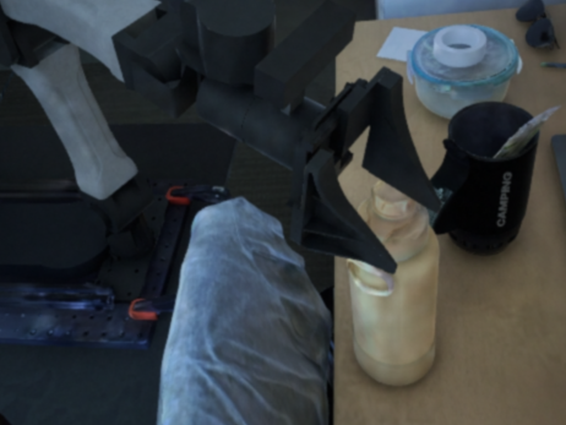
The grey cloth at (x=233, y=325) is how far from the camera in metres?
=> ~0.696 m
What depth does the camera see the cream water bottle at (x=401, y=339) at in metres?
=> ~0.726 m
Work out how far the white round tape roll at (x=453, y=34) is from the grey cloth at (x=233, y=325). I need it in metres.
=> ~0.627 m
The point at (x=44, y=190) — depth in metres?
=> ~1.098 m
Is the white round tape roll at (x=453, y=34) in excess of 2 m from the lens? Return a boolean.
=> false
